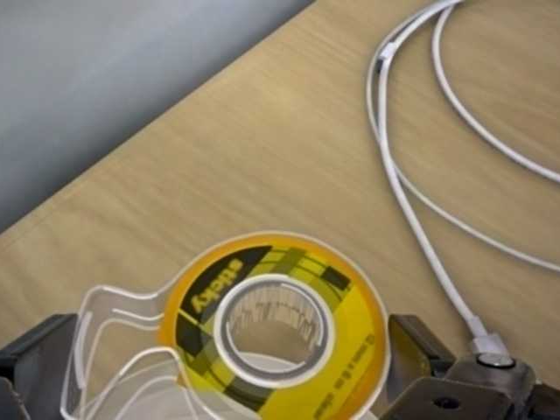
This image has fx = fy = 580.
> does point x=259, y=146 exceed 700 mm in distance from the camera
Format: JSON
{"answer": false}
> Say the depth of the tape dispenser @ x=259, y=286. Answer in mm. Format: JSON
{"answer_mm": 139}
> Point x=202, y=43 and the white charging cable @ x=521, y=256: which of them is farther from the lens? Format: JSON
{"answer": "point x=202, y=43"}
